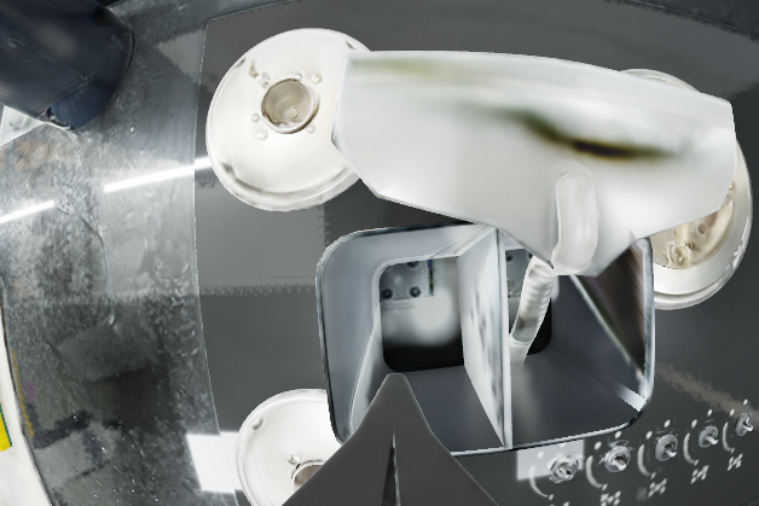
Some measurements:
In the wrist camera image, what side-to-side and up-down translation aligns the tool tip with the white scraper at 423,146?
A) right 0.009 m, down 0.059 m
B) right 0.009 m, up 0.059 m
B)
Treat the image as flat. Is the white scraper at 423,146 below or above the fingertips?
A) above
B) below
A)
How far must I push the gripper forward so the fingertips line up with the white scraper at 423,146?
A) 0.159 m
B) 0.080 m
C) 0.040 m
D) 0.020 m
C)
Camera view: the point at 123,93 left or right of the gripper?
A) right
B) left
B)
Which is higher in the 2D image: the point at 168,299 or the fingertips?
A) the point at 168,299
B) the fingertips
A)
